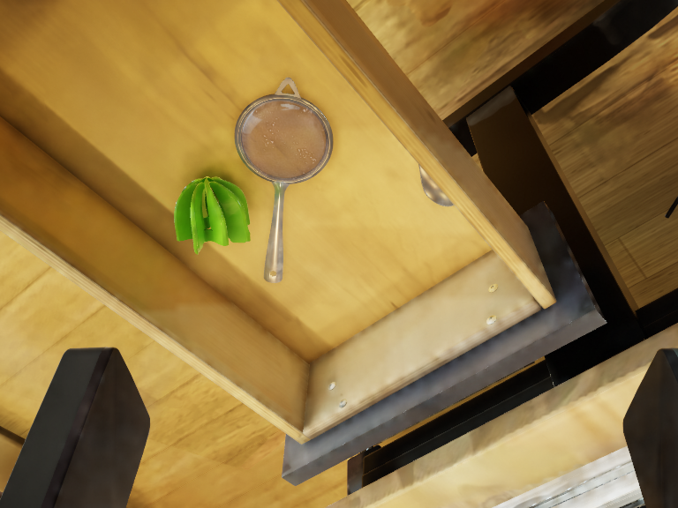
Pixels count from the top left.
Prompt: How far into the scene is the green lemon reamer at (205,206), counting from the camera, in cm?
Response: I'd estimate 52.5cm.

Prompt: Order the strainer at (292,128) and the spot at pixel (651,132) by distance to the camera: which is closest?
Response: The strainer at (292,128), it seems.

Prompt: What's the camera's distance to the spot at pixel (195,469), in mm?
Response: Around 1742mm.

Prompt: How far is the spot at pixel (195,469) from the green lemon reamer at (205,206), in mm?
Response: I get 1394mm.

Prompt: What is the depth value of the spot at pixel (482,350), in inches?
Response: It's 19.8in away.

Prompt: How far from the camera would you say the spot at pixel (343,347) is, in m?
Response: Somewhere near 0.620m.

